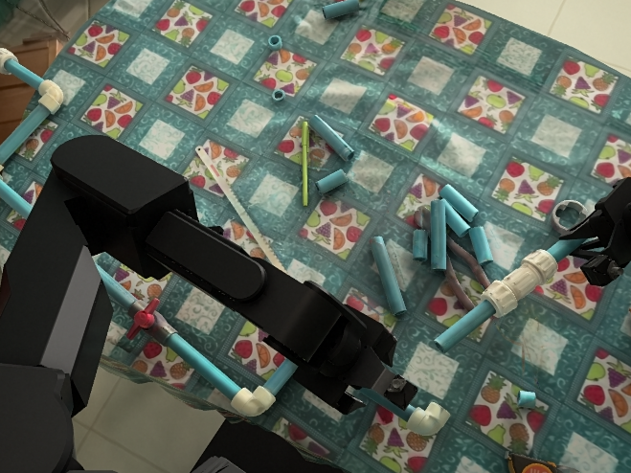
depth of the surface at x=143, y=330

It's about 84.3 cm away.

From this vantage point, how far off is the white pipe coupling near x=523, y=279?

The camera is 73.0 cm from the white pipe coupling near x=523, y=279.

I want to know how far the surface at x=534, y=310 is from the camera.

About 83.1 cm.

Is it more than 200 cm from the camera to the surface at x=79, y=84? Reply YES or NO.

NO

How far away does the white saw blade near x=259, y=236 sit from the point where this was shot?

91.4 cm from the camera.

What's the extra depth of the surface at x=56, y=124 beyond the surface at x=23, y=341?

By about 53.2 cm.

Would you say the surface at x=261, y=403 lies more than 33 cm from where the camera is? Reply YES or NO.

YES

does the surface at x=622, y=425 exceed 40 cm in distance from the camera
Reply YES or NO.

YES

